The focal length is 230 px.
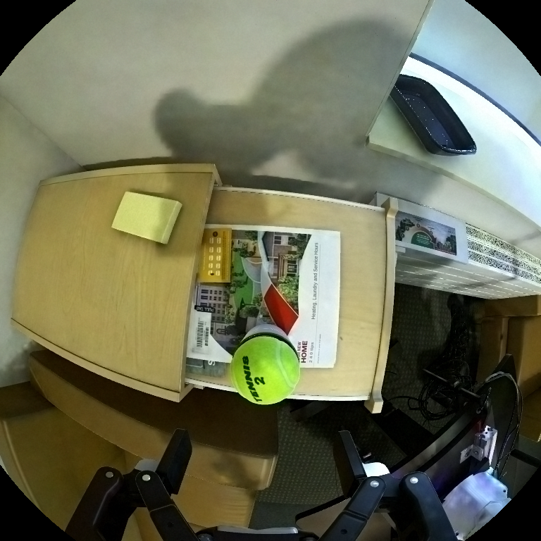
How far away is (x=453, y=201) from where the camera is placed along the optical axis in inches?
16.52

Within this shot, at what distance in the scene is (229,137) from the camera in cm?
39.4

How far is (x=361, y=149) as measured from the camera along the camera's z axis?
363 millimetres

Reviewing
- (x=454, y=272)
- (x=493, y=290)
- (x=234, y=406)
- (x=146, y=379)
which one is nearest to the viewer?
(x=146, y=379)

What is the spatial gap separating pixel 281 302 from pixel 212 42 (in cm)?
39.6

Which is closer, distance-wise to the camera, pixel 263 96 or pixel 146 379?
pixel 263 96

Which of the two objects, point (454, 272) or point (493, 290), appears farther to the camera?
point (493, 290)

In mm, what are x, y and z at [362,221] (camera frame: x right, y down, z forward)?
(163, -87, 379)

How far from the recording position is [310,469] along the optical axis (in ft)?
2.982

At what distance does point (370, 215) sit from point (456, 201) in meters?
0.284

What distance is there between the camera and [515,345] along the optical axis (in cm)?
63.5

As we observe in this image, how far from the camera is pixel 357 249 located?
37.2 cm

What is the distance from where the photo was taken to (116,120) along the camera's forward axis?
0.329m

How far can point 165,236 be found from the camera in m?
0.321

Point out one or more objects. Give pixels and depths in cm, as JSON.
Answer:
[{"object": "grey-green document", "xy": [213, 367], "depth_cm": 33.9}, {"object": "dark blue tray", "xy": [444, 124], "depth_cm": 32.6}, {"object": "pale yellow block", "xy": [158, 212], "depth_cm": 32.2}, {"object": "yellow card", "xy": [210, 263], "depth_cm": 36.1}, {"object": "tennis ball", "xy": [265, 365], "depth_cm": 17.6}]

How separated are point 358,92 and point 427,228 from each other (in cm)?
37.9

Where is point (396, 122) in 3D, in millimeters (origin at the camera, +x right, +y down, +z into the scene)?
(242, -284, 328)

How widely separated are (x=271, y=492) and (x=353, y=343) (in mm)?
1277
